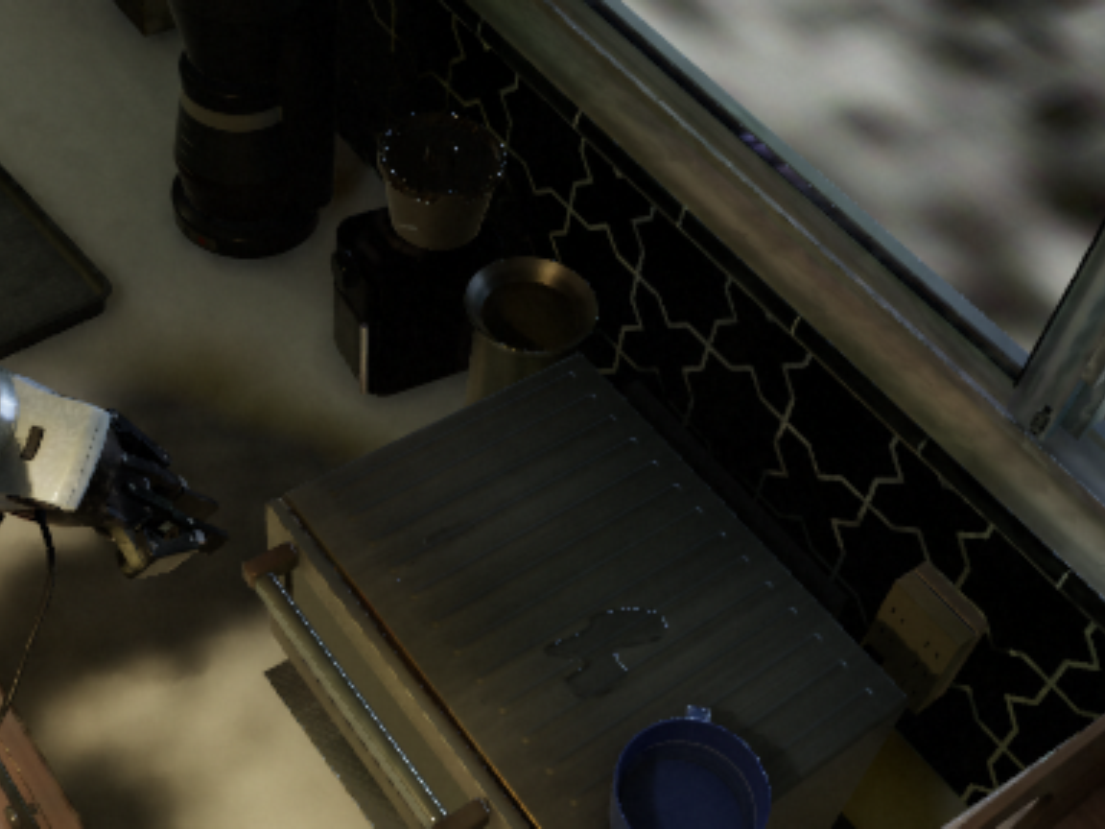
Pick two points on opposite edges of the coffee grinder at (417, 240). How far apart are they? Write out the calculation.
Actual size: about 29.0 cm
Edge pixels: (413, 388), (421, 112)
Size in the image = sqrt((421 - 413)^2 + (388 - 112)^2) = 276 px
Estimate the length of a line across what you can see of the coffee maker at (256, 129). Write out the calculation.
Actual size: about 16.7 cm
Edge pixels: (176, 129), (336, 129)
Size in the image = 336 - 176 = 160 px
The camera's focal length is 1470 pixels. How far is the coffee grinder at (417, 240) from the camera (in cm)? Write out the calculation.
Distance = focal length * actual size / size in the image = 1470 * 29.0 / 276 = 154.5 cm
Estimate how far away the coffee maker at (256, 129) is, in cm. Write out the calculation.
Distance = focal length * actual size / size in the image = 1470 * 16.7 / 160 = 153.4 cm
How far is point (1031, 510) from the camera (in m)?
1.15
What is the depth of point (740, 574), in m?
1.16
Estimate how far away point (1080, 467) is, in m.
1.19
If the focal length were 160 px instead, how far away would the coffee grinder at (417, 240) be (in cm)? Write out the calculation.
Distance = focal length * actual size / size in the image = 160 * 29.0 / 276 = 16.8 cm
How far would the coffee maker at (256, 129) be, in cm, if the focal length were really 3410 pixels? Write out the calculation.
Distance = focal length * actual size / size in the image = 3410 * 16.7 / 160 = 355.9 cm
